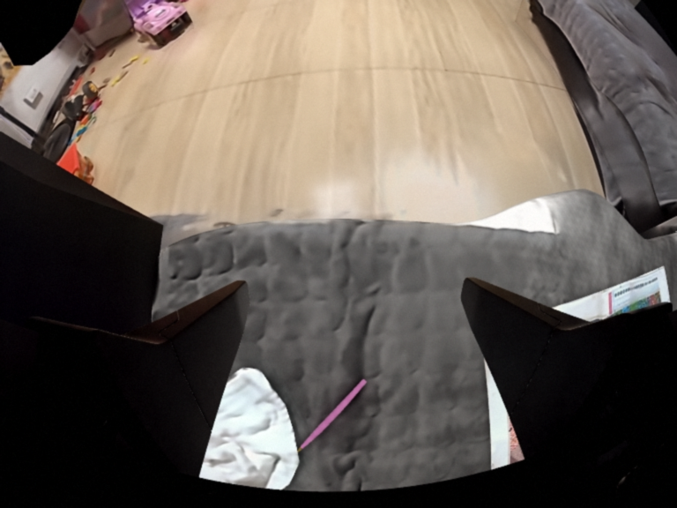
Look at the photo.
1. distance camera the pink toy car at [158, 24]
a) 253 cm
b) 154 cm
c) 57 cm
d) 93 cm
d)
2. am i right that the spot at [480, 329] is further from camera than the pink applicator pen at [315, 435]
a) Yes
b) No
b)
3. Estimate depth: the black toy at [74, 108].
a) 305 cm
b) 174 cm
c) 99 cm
c)
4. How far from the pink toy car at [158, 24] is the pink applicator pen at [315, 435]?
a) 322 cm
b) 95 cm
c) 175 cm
c)
